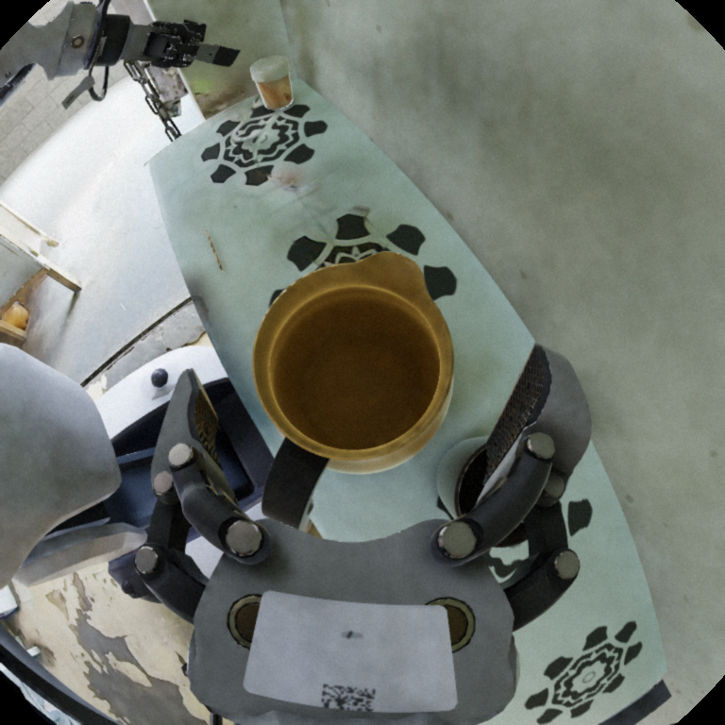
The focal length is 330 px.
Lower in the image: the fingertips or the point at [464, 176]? The fingertips
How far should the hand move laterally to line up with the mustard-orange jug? 11 millimeters to the left
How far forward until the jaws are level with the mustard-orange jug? About 71 millimeters
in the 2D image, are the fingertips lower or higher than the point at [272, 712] Higher
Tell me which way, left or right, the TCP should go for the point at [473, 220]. Right
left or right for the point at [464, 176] Right
